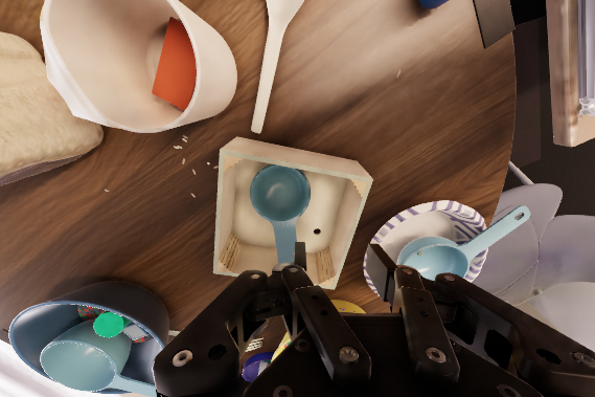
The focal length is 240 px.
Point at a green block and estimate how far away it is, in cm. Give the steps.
Location: (115, 322)
Edge pixels: (101, 314), (119, 333)
Size in the image = sqrt((119 - 101)^2 + (333 - 314)^2) = 26 px
Real size ≈ 2.9 cm
Depth = focal length * real size / size in the image = 240 * 2.9 / 26 = 26.8 cm
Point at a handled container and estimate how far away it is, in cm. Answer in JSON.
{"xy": [450, 261], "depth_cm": 30.6}
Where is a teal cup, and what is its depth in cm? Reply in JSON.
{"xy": [83, 359], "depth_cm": 33.2}
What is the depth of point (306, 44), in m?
0.214
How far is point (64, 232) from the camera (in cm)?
29.0
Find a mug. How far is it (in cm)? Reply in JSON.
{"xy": [112, 6], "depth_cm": 14.7}
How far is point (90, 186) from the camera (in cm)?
26.6
